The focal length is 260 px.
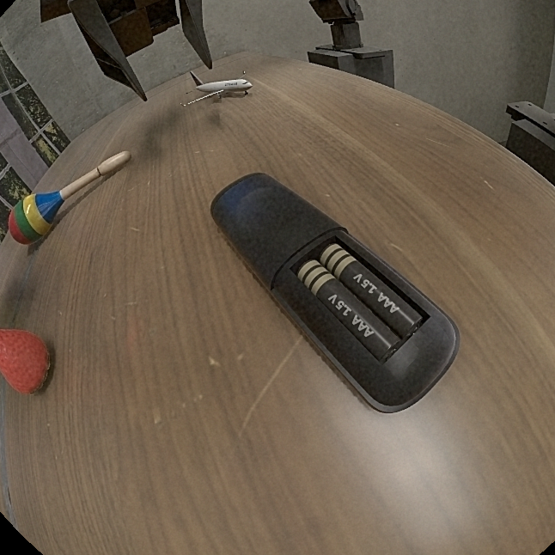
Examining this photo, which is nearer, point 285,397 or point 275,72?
point 285,397

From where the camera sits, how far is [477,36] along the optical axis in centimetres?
68.8

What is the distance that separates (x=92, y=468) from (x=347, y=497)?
119 millimetres

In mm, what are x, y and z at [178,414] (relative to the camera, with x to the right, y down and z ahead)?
(-42, 57, 94)

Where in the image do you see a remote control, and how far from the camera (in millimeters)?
(261, 229), 110 millimeters

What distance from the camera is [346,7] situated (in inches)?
11.56

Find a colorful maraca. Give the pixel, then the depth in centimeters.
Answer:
(39, 214), 21.4 centimeters

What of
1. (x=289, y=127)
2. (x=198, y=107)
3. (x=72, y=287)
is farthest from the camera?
(x=198, y=107)

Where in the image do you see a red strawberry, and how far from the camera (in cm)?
(20,368), 9.7 cm

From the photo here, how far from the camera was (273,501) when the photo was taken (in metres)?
0.068

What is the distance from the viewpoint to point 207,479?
7.7cm

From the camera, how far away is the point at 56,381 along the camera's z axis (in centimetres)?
11.7

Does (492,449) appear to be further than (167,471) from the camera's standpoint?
No

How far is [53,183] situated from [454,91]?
1797mm

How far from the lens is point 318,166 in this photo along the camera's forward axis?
0.521 feet

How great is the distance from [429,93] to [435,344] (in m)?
1.530

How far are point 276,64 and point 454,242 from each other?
50.8 cm

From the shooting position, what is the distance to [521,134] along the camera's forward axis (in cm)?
14.7

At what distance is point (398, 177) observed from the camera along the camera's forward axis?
0.447 ft

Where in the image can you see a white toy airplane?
(222, 89)

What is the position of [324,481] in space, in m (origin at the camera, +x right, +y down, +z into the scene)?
(0.015, 0.069, 0.069)
